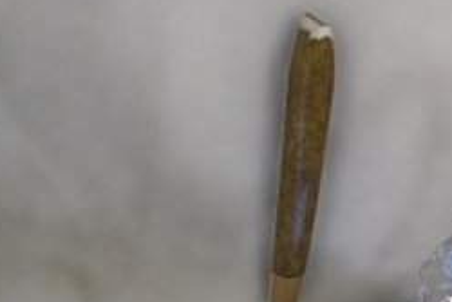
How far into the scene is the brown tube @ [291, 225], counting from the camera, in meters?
Approx. 0.133 m
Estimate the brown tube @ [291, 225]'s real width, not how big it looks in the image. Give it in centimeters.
Approx. 1.3 cm
